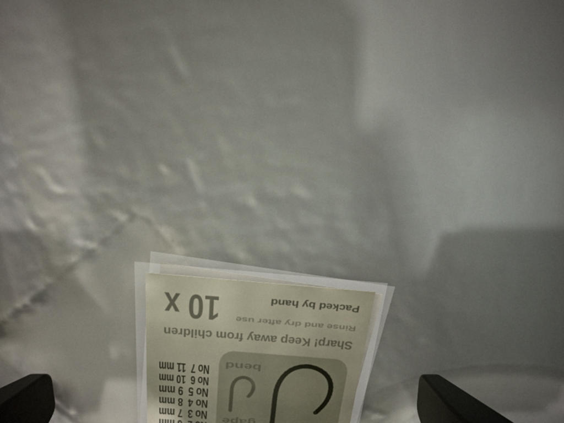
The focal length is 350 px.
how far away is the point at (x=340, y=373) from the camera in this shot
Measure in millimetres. About 107 mm
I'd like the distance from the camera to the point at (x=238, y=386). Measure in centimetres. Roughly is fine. About 11 cm
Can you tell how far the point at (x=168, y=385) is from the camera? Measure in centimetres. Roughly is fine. About 11 cm
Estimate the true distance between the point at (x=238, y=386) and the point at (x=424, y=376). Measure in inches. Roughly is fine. About 2 in
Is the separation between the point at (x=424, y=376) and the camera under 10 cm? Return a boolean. True
